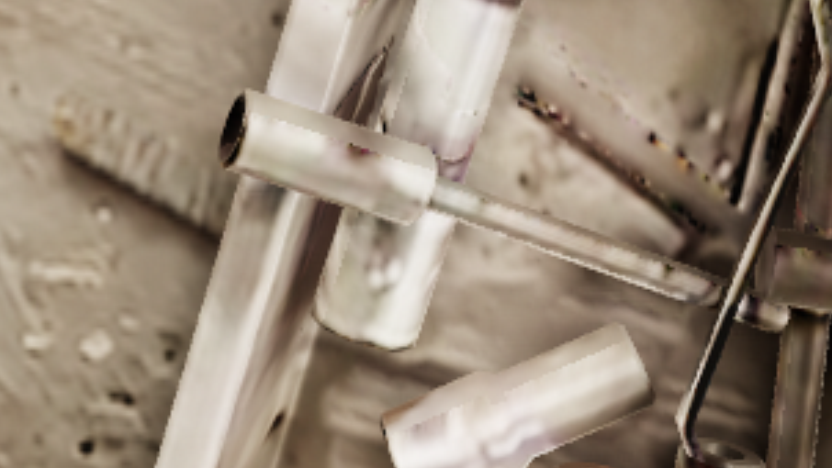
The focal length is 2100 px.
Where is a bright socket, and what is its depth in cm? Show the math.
Position in the image: (442, 466)
Edge pixels: (397, 466), (641, 361)
Span in pixels = sqrt((641 - 397)**2 + (466 - 361)**2) = 266 px
Real span ~ 6.2 cm
Depth = focal length * real span / span in pixels = 2100 * 6.2 / 266 = 48.9 cm
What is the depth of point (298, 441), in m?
0.517
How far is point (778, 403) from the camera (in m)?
0.509
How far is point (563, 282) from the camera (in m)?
0.514
